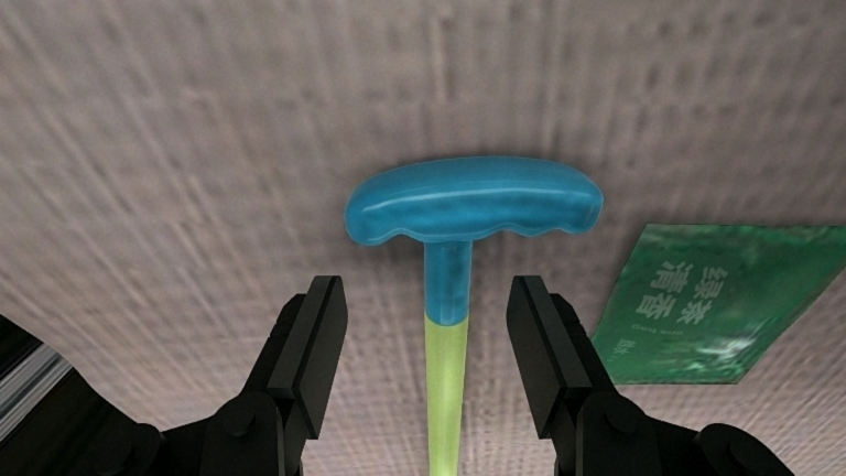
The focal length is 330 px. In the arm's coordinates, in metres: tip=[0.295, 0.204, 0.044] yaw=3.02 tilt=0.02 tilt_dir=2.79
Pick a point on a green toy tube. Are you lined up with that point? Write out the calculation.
Green toy tube: pixel (438, 218)
Going straight down, the gripper lands at: (426, 268)
Error right in the image ≈ 0.004 m
Error up in the image ≈ 0.025 m
Image right, in the arm's axes = (cos(yaw), sin(yaw)) = (cos(3.02), sin(3.02)) = (-0.993, 0.121)
Image up, in the arm's axes = (-sin(yaw), cos(yaw)) = (-0.121, -0.993)
Move = error right × image right + error up × image up = 0.004 × (-0.993, 0.121) + 0.025 × (-0.121, -0.993) = (-0.007, -0.024) m
Target = tip + move = (0.295, 0.204) + (-0.007, -0.024) = (0.288, 0.180) m
Length of the move = √((-0.007)² + (-0.024)²) = 0.025 m
Lined up (within 0.02 m)? 0.025 ≥ 0.02, so no
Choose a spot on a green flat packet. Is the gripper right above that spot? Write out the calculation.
Green flat packet: pixel (682, 284)
Going straight down, the gripper lands at: (426, 268)
Error right in the image ≈ 0.103 m
Error up in the image ≈ -0.016 m
Image right, in the arm's axes = (cos(yaw), sin(yaw)) = (cos(3.02), sin(3.02)) = (-0.993, 0.121)
Image up, in the arm's axes = (-sin(yaw), cos(yaw)) = (-0.121, -0.993)
Move = error right × image right + error up × image up = 0.103 × (-0.993, 0.121) + (-0.016) × (-0.121, -0.993) = (-0.100, 0.028) m
Target = tip + move = (0.295, 0.204) + (-0.100, 0.028) = (0.195, 0.232) m
Length of the move = √((-0.100)² + 0.028²) = 0.104 m
Lined up (within 0.02 m)? 0.104 ≥ 0.02, so no
